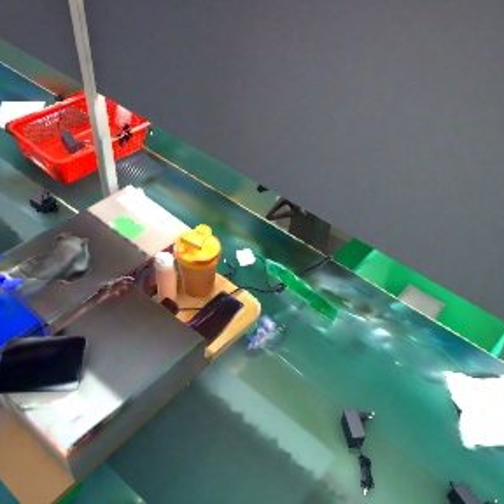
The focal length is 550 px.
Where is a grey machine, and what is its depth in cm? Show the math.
Pixel: (90, 420)
Opposite edges: (32, 435), (178, 306)
Size in the image = sqrt((178 - 32)^2 + (435 - 306)^2) = 195 px
Real size: about 34.4 cm
Distance from the camera = focal length * real size / size in the image = 550 * 34.4 / 195 = 97.0 cm
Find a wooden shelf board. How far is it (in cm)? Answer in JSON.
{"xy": [34, 478], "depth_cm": 92.6}
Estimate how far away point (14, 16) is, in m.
1.188
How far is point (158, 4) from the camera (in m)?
0.878
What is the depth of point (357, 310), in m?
1.327
